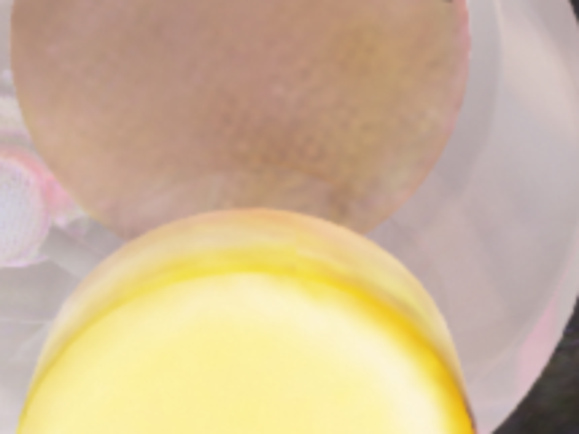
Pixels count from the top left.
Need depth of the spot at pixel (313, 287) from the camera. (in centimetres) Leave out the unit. 8.8
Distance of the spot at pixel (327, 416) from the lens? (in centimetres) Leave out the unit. 9.1
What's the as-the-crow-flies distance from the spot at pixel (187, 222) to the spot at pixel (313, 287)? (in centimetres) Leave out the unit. 1.4
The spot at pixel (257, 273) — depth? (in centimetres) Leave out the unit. 8.8
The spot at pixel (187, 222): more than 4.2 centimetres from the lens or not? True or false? True
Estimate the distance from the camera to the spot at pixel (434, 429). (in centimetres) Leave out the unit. 9.1
